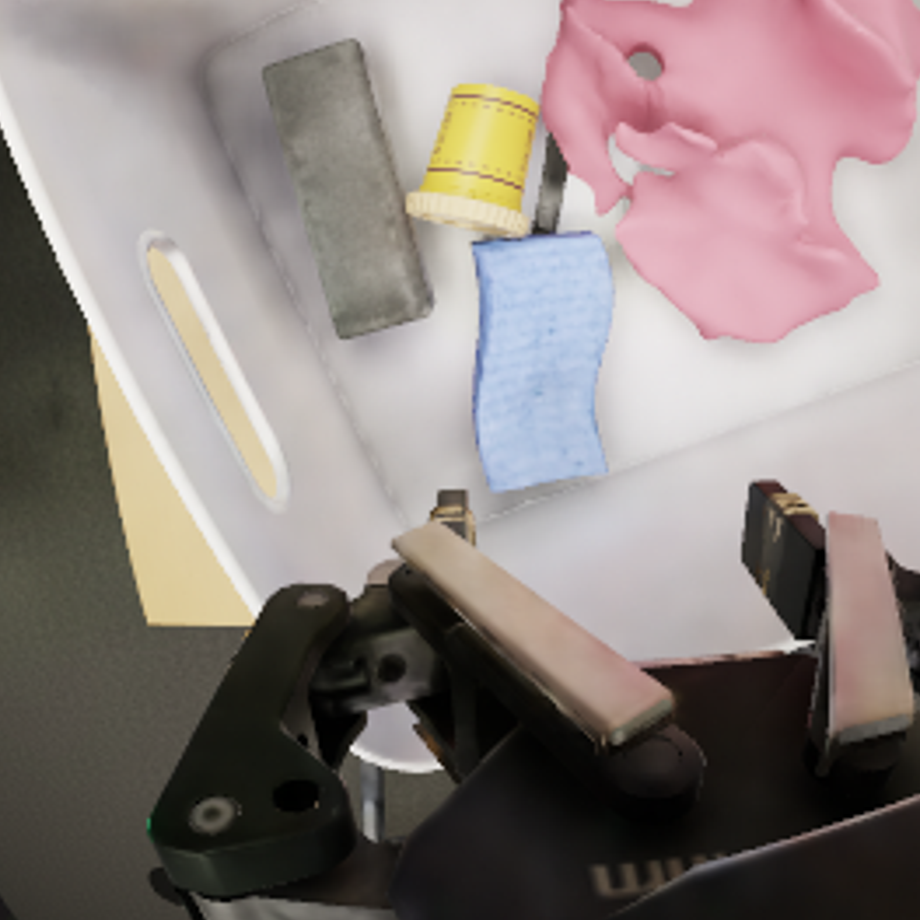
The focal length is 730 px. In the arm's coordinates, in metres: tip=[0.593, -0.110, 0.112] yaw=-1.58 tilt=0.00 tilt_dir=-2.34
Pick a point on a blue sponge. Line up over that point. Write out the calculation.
Blue sponge: at (561, 358)
Going straight down, the gripper lands at: (547, 367)
Offset right in the picture ≈ 0.006 m
Offset up in the picture ≈ 0.003 m
Picture right, in the arm's axes = (cos(yaw), sin(yaw)) = (cos(-1.58), sin(-1.58)) = (-0.009, -1.000)
Picture up, in the arm's axes = (-sin(yaw), cos(yaw)) = (1.000, -0.009)
Move = offset right × picture right + offset up × picture up = 0.006 × (-0.009, -1.000) + 0.003 × (1.000, -0.009) = (0.003, -0.006) m
Goal = tip + move = (0.593, -0.110) + (0.003, -0.006) = (0.596, -0.116) m
Length of the move = √(0.003² + (-0.006)²) = 0.007 m
Already lined up (within 0.02 m)? 0.007 < 0.02, so yes
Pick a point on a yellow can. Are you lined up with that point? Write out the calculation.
Yellow can: at (501, 148)
Going straight down, the gripper lands at: (547, 367)
Offset right in the picture ≈ -0.018 m
Offset up in the picture ≈ 0.094 m
Picture right, in the arm's axes = (cos(yaw), sin(yaw)) = (cos(-1.58), sin(-1.58)) = (-0.009, -1.000)
Picture up, in the arm's axes = (-sin(yaw), cos(yaw)) = (1.000, -0.009)
Move = offset right × picture right + offset up × picture up = -0.018 × (-0.009, -1.000) + 0.094 × (1.000, -0.009) = (0.094, 0.017) m
Goal = tip + move = (0.593, -0.110) + (0.094, 0.017) = (0.687, -0.093) m
Length of the move = √(0.094² + 0.017²) = 0.096 m
Lined up (within 0.02 m)? 0.096 ≥ 0.02, so no
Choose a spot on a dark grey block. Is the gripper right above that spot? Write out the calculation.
Dark grey block: at (341, 124)
Going straight down, the gripper lands at: (547, 367)
Offset right in the picture ≈ -0.082 m
Offset up in the picture ≈ 0.109 m
Picture right, in the arm's axes = (cos(yaw), sin(yaw)) = (cos(-1.58), sin(-1.58)) = (-0.009, -1.000)
Picture up, in the arm's axes = (-sin(yaw), cos(yaw)) = (1.000, -0.009)
Move = offset right × picture right + offset up × picture up = -0.082 × (-0.009, -1.000) + 0.109 × (1.000, -0.009) = (0.110, 0.081) m
Goal = tip + move = (0.593, -0.110) + (0.110, 0.081) = (0.703, -0.029) m
Length of the move = √(0.110² + 0.081²) = 0.137 m
Lined up (within 0.02 m)? 0.137 ≥ 0.02, so no
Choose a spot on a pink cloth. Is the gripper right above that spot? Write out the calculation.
Pink cloth: at (746, 236)
Going straight down, the gripper lands at: (547, 367)
Offset right in the picture ≈ 0.085 m
Offset up in the picture ≈ 0.060 m
Picture right, in the arm's axes = (cos(yaw), sin(yaw)) = (cos(-1.58), sin(-1.58)) = (-0.009, -1.000)
Picture up, in the arm's axes = (-sin(yaw), cos(yaw)) = (1.000, -0.009)
Move = offset right × picture right + offset up × picture up = 0.085 × (-0.009, -1.000) + 0.060 × (1.000, -0.009) = (0.059, -0.086) m
Goal = tip + move = (0.593, -0.110) + (0.059, -0.086) = (0.652, -0.196) m
Length of the move = √(0.059² + (-0.086)²) = 0.104 m
Lined up (within 0.02 m)? 0.104 ≥ 0.02, so no
